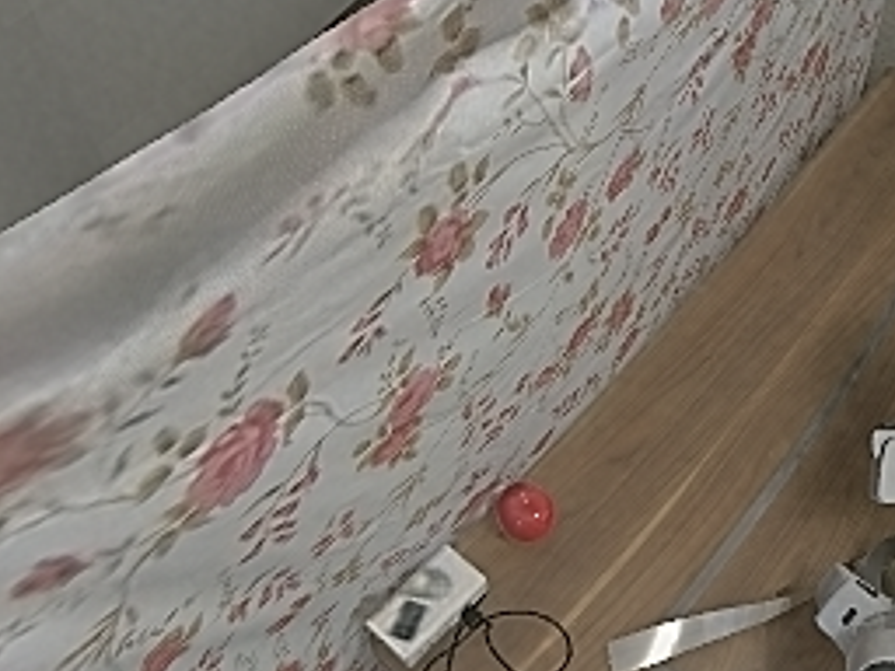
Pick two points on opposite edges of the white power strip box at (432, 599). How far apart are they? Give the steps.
Real span ≈ 14.2 cm
Edge pixels: (386, 646), (470, 562)
Span in pixels = sqrt((470 - 386)^2 + (646 - 562)^2) = 119 px
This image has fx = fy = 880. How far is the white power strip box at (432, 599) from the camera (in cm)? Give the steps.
Depth = focal length * real span / span in pixels = 880 * 14.2 / 119 = 105.0 cm
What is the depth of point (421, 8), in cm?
43.2
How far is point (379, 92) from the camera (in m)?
0.451
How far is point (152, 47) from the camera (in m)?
1.169
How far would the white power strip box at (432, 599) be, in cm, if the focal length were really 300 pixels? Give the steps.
Depth = focal length * real span / span in pixels = 300 * 14.2 / 119 = 35.8 cm
